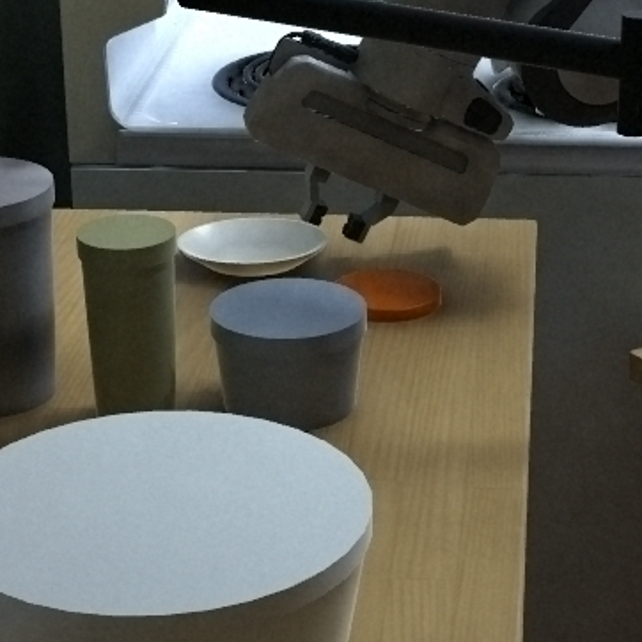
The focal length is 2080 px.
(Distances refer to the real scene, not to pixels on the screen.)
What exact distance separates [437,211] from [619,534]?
0.570 m

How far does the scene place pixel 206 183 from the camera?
77.26 inches

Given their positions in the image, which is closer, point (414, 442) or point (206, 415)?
point (206, 415)

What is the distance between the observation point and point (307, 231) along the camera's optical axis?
165.7 cm

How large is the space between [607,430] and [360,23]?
763 millimetres

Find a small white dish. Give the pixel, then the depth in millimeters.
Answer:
(265,240), 1667 millimeters

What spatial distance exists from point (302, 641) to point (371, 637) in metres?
0.107

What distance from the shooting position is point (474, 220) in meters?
1.720

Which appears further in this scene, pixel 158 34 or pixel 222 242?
pixel 158 34

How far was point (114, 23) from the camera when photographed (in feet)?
6.274

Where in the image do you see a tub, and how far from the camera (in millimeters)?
(135, 286), 1318 millimeters

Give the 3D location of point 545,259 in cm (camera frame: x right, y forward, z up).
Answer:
(21.2, 196.0, 5.8)

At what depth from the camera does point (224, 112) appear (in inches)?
79.03

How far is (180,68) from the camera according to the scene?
2143mm

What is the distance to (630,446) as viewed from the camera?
2.027m

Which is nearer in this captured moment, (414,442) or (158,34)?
(414,442)

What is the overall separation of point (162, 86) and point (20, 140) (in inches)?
6.44

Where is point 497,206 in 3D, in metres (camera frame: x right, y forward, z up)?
(0.165, 1.944, 0.107)

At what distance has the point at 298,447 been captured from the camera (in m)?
1.134
